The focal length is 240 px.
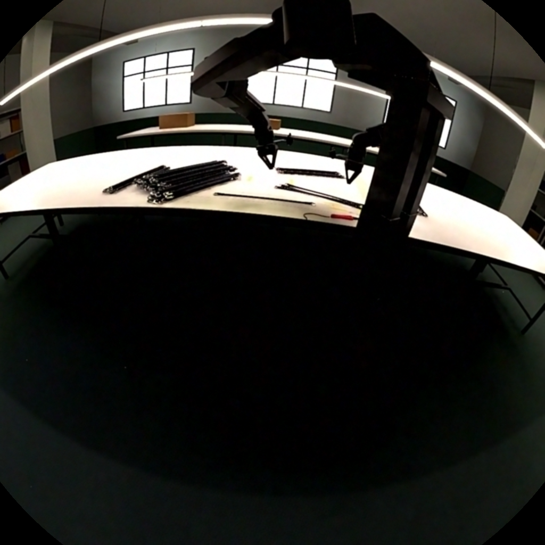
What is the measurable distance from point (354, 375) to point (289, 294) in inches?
30.33

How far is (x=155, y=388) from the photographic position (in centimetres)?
92.1

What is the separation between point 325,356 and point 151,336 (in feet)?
3.05

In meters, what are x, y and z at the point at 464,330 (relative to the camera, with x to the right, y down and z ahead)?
(1.469, 0.446, 1.358)

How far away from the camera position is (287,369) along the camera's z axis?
0.83 metres

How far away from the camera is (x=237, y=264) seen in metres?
1.70

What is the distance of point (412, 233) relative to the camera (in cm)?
75.2

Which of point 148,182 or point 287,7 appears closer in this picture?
point 287,7

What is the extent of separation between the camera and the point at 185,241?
187.7 centimetres

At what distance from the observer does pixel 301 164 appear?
1319 millimetres

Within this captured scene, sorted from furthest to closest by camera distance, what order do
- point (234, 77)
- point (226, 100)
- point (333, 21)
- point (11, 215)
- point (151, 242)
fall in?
point (151, 242) > point (11, 215) > point (226, 100) > point (234, 77) > point (333, 21)

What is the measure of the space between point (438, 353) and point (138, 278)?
208.5 cm

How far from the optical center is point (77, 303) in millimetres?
1212

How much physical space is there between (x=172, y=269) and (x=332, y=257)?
49.21 inches

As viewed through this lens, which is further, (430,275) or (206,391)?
(430,275)

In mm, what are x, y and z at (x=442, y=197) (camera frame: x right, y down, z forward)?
(1249, -555, 1373)

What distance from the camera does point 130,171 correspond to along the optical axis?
1057 mm

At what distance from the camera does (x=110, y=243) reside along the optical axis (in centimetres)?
148.3

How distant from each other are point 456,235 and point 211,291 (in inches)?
55.09

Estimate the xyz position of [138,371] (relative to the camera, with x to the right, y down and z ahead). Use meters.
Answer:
(-0.665, 0.488, 0.971)

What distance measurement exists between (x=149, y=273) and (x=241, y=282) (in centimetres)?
67.7

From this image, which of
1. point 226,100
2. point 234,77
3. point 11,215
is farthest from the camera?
point 11,215
